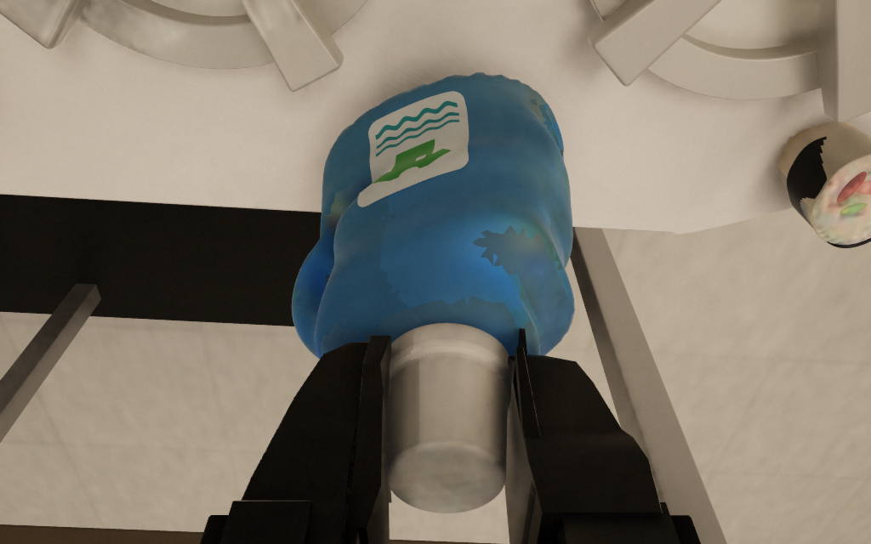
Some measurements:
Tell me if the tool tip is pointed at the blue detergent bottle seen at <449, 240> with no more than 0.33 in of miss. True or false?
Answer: false
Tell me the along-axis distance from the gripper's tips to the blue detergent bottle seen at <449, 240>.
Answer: about 1.3 cm
